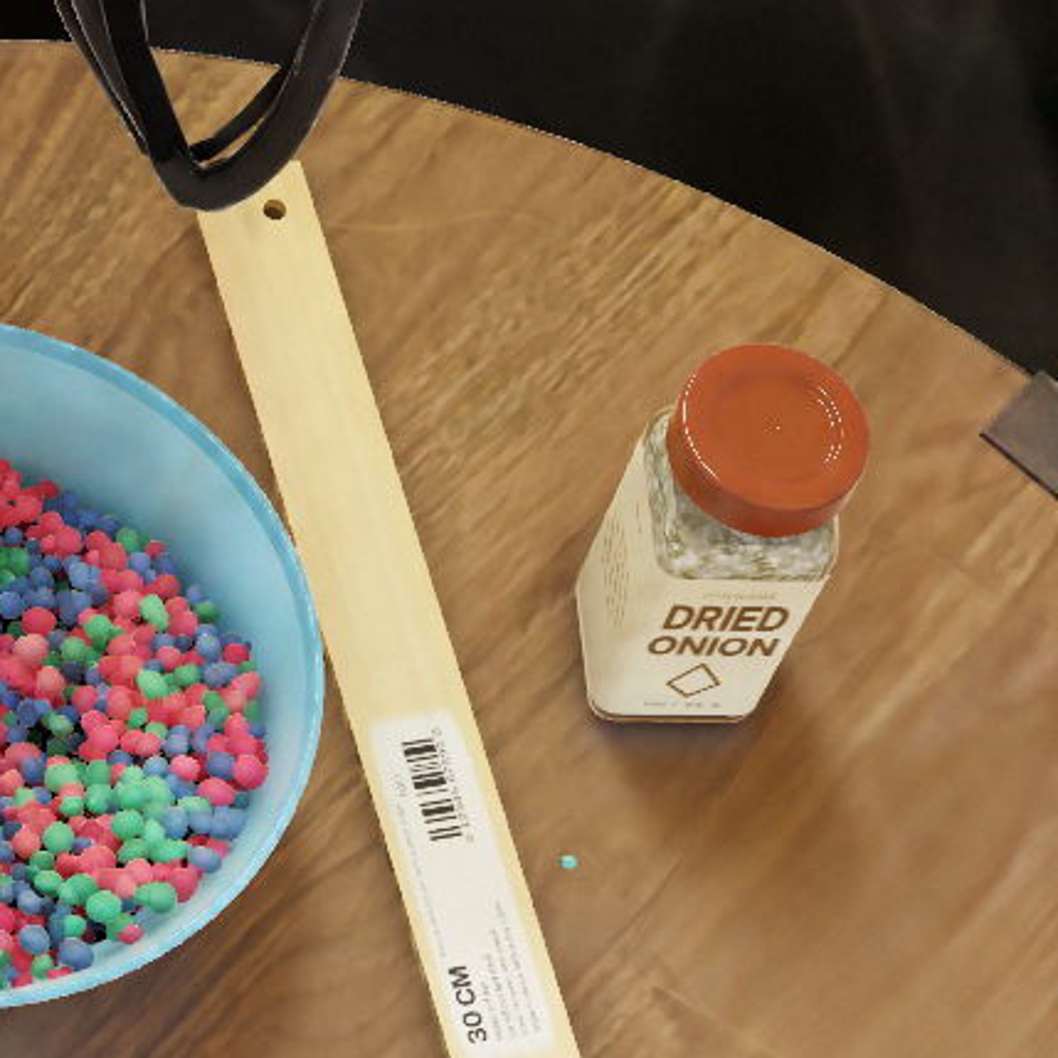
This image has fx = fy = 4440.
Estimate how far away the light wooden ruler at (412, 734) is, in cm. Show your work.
Real span ~ 3.1 cm
Opposite edges: (355, 752), (473, 717)
Apparent span = sqrt((473 - 355)**2 + (752 - 717)**2) = 123 px
Distance from the camera = focal length * real span / apparent span = 4440 * 3.1 / 123 = 111.9 cm
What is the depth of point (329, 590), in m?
1.08
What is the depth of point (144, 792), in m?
0.99
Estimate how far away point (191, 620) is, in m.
1.02
